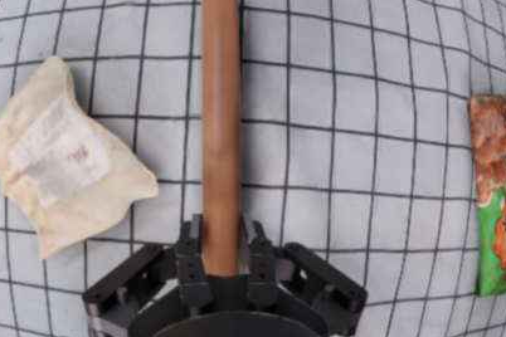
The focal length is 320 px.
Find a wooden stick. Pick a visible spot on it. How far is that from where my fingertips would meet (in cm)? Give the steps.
Where the fingertips would meet: pixel (221, 230), depth ≈ 21.9 cm
Wooden stick: pixel (217, 104), depth ≈ 19.8 cm
Ahead = object depth - fingertip depth = 19.8 - 21.9 = -2.1 cm
Right of the fingertips ≈ -0.3 cm
Down from the fingertips ≈ -8.1 cm
Total distance = sqrt(ahead^2 + right^2 + down^2) = sqrt((-2.1)^2 + (-0.3)^2 + (-8.1)^2) = 8.4 cm
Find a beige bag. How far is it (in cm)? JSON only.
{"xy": [50, 137], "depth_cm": 20.4}
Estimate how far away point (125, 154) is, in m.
0.207
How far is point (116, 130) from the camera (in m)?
0.234
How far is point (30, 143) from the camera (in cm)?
20.6
